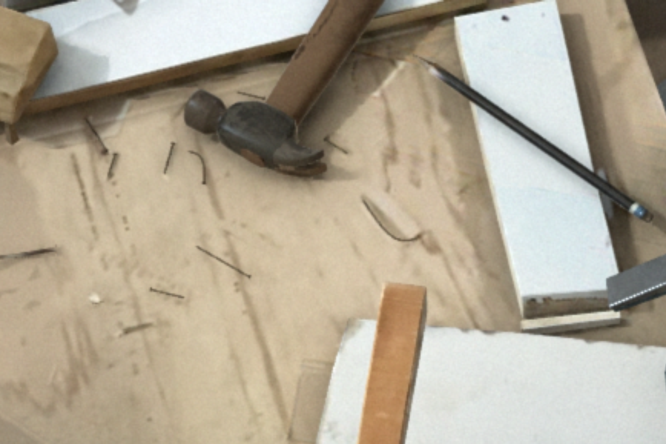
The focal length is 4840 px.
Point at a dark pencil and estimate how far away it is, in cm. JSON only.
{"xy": [591, 175], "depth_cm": 293.6}
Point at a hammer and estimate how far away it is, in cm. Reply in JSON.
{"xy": [301, 83], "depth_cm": 295.6}
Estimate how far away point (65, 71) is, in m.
2.963
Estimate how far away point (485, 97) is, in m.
2.959
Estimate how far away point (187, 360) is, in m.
2.889
